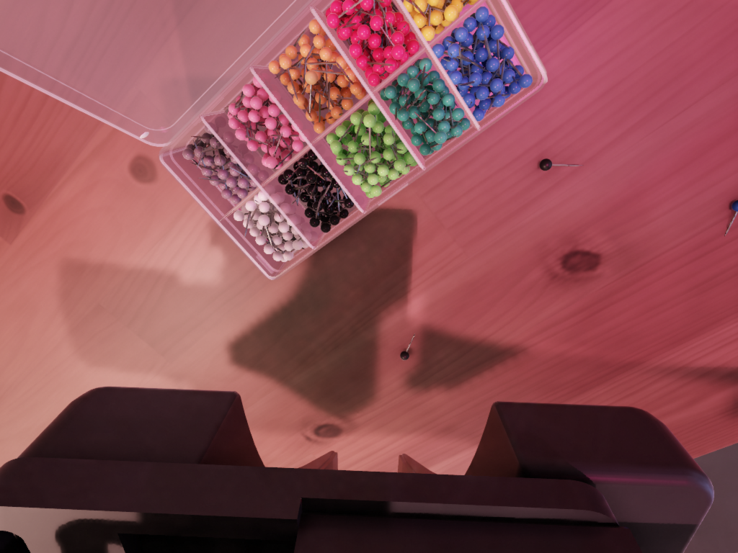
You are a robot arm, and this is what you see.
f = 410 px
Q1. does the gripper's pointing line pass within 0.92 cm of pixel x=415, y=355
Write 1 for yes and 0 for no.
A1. 0

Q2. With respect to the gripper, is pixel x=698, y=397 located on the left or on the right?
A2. right

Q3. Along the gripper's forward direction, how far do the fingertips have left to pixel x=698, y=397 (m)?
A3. 0.050 m

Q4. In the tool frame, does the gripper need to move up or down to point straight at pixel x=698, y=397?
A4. down

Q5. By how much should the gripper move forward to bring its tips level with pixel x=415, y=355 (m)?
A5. 0.060 m

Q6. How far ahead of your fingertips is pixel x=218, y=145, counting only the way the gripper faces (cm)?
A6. 5.7 cm

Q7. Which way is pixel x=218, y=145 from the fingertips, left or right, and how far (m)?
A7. left: 0.060 m

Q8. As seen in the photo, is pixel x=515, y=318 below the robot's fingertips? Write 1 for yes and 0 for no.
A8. 0

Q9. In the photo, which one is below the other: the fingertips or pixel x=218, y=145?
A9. the fingertips

